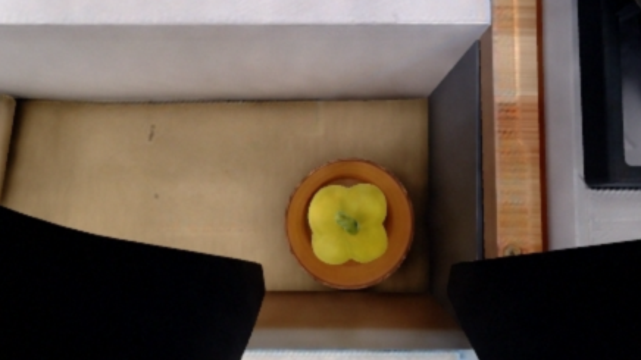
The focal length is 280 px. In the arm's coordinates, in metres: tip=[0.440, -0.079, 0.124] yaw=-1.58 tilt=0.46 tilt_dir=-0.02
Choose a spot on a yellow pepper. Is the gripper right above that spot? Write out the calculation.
Yellow pepper: at (353, 237)
Going straight down, the gripper lands at: (350, 246)
Error right in the image ≈ 0.002 m
Error up in the image ≈ 0.005 m
Image right, in the arm's axes = (cos(yaw), sin(yaw)) = (cos(-1.58), sin(-1.58)) = (-0.009, -1.000)
Image up, in the arm's axes = (-sin(yaw), cos(yaw)) = (1.000, -0.009)
Move = error right × image right + error up × image up = 0.002 × (-0.009, -1.000) + 0.005 × (1.000, -0.009) = (0.005, -0.002) m
Goal = tip + move = (0.440, -0.079) + (0.005, -0.002) = (0.445, -0.081) m
Distance to move = √(0.005² + (-0.002)²) = 0.005 m
Lined up (within 0.02 m)? 0.005 < 0.02, so yes
